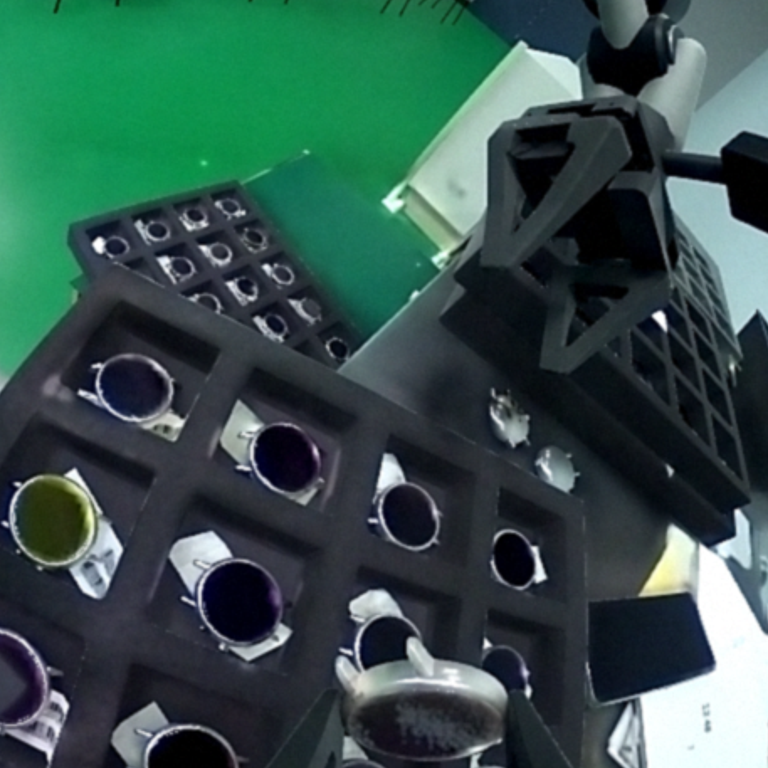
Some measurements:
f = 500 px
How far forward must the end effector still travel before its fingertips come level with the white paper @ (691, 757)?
9.6 centimetres
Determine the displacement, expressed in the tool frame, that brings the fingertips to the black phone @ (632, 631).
14.9 centimetres right; 18.7 centimetres down; 17.2 centimetres forward
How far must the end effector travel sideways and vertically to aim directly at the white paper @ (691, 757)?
20.7 centimetres right; 28.4 centimetres down
